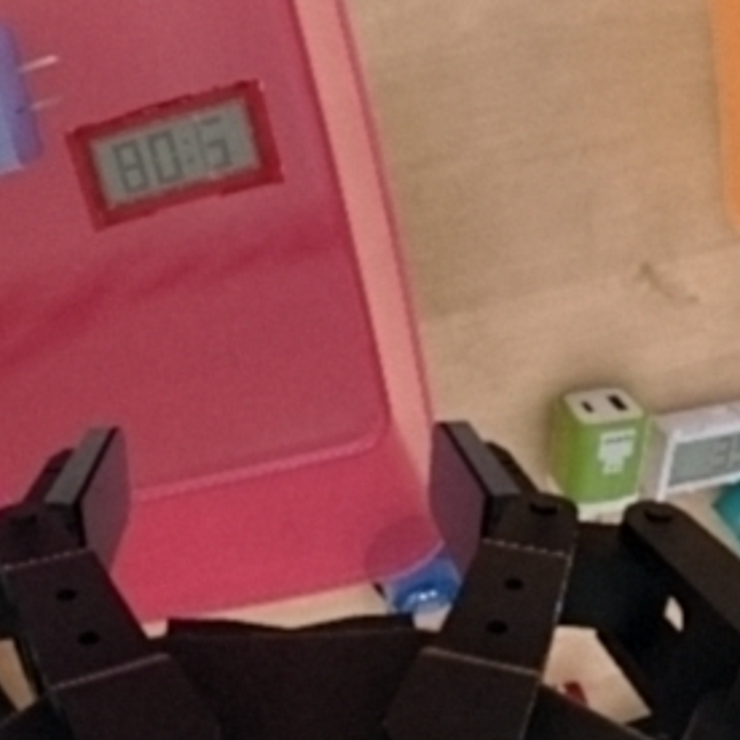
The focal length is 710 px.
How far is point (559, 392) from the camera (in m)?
0.268
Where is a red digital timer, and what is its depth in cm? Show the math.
Pixel: (239, 154)
Endpoints: (77, 181), (273, 128)
Size in pixels = sqrt((273 - 77)^2 + (181 - 128)^2) = 203 px
Physical size: about 6.3 cm
Depth = focal length * physical size / size in pixels = 710 * 6.3 / 203 = 22.0 cm
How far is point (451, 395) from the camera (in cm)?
26.7
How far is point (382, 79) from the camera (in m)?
0.222
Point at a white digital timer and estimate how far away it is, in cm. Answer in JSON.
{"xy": [685, 451], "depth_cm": 26.4}
